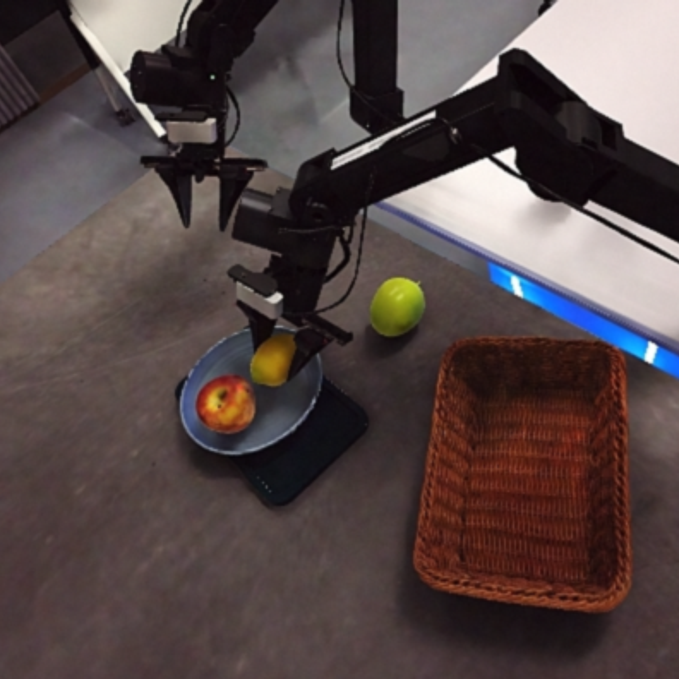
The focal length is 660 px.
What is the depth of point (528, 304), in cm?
87.0
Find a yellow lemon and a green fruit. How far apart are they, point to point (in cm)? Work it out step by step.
Yellow lemon: at (275, 366), depth ≈ 82.4 cm
Green fruit: at (395, 299), depth ≈ 84.2 cm
Offset in the image plane ≈ 17.2 cm
Depth offset = 84.2 - 82.4 = 1.8 cm
Total distance = √(offset in the image plane² + depth offset²) = √(17.2² + 1.8²) = 17.3 cm
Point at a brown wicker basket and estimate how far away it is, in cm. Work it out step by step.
Pixel: (587, 563)
Edge pixels: (427, 457), (629, 480)
Apparent size = √((629 - 427)² + (480 - 457)²) = 203 px
Physical size ≈ 19.8 cm
Distance = focal length × physical size / apparent size = 660 × 19.8 / 203 = 64.4 cm
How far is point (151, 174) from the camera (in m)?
1.321
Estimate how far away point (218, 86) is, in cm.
86.0
